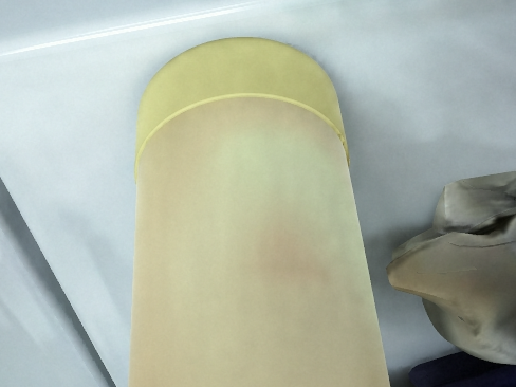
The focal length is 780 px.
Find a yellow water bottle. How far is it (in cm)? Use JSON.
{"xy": [305, 346], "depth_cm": 23.6}
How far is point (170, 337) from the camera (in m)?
0.25
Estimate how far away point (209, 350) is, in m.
0.24
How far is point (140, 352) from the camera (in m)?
0.26
